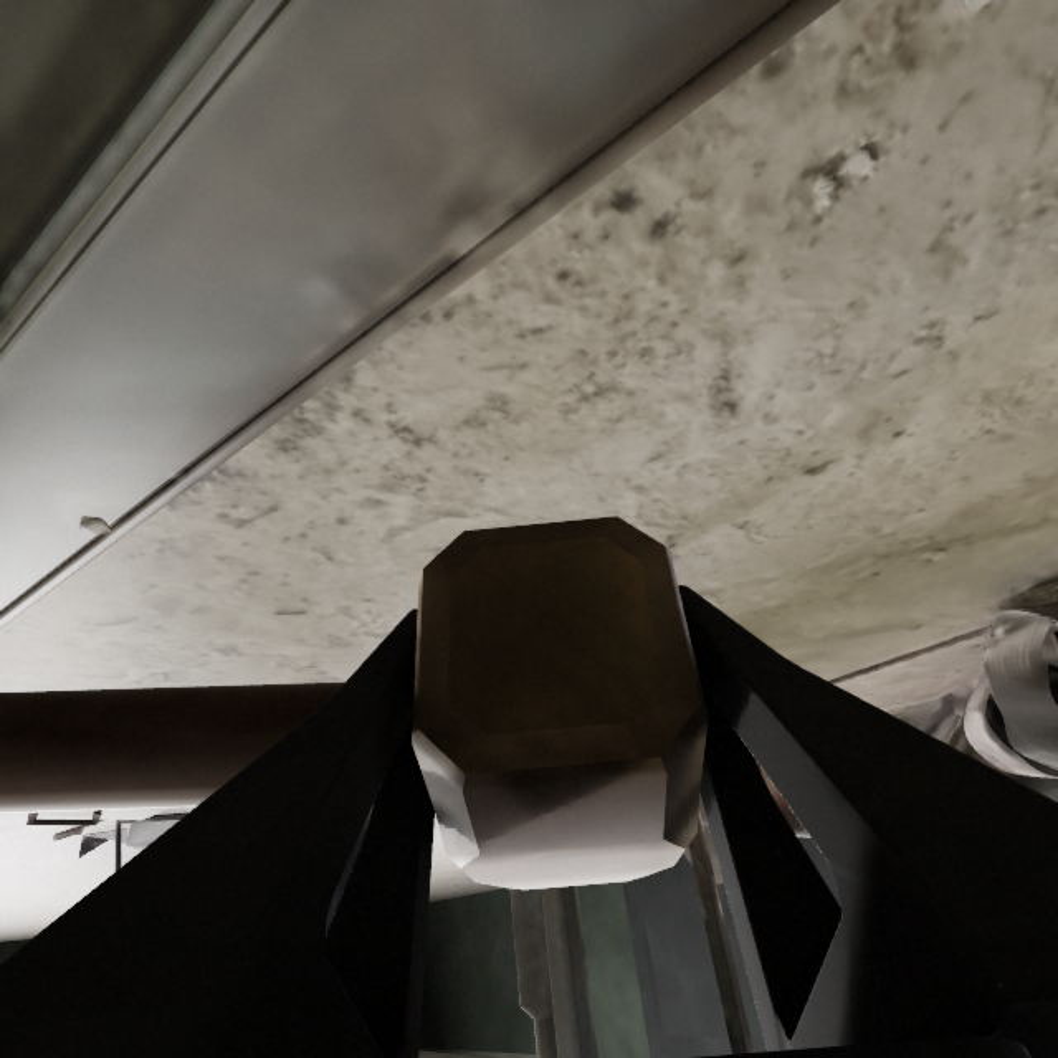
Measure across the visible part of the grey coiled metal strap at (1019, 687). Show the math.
Actual size ≈ 9.0 cm
Edge pixels: (990, 687), (1049, 687)
Apparent size = 1049 - 990 = 59 px
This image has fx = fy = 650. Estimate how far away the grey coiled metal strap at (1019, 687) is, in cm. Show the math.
Distance = focal length × actual size / apparent size = 650 × 9.0 / 59 = 99.2 cm
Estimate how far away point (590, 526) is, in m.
0.096
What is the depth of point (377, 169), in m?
0.120
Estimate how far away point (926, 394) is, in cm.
48.0
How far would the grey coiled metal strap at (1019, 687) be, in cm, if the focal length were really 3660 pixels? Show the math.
Distance = focal length × actual size / apparent size = 3660 × 9.0 / 59 = 558.3 cm
